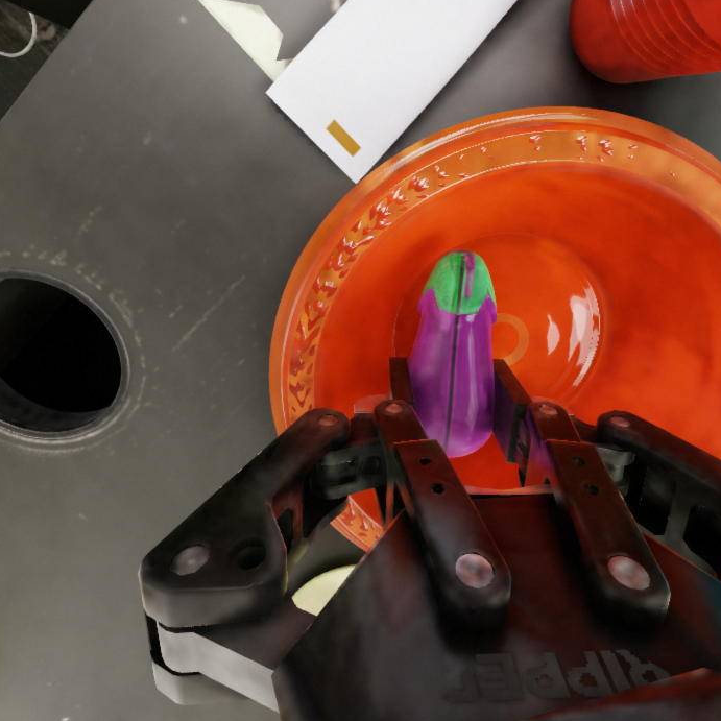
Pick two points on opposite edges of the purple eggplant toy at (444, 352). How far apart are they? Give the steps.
Physical span ≈ 2.9 cm
Opposite edges: (411, 352), (492, 354)
Span in pixels = √((492 - 411)² + (354 - 352)²) = 81 px
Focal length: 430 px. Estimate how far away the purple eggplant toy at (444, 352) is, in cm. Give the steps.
Depth = focal length × physical span / span in pixels = 430 × 2.9 / 81 = 15.4 cm
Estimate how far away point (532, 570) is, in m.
0.08
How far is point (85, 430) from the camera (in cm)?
19.9
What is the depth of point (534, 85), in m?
0.17
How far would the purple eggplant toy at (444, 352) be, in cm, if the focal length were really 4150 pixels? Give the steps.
Depth = focal length × physical span / span in pixels = 4150 × 2.9 / 81 = 148.6 cm
